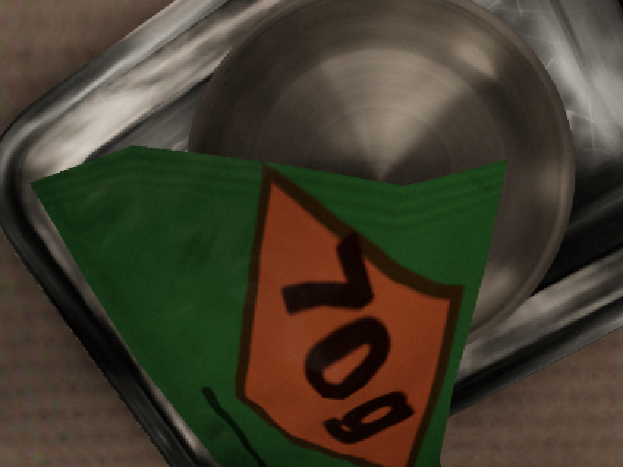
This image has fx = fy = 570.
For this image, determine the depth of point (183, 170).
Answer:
Along the camera's viewing axis, point (183, 170) is 12.1 centimeters out.
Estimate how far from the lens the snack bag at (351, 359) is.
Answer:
The snack bag at (351, 359) has a depth from the camera of 11.4 centimeters.
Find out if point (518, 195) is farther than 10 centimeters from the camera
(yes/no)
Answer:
Yes
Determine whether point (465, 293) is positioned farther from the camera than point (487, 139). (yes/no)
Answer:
No
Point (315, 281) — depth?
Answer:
Along the camera's viewing axis, point (315, 281) is 11.7 centimeters out.
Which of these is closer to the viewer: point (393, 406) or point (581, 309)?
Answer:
From the camera's viewpoint, the closer of point (393, 406) and point (581, 309) is point (393, 406).
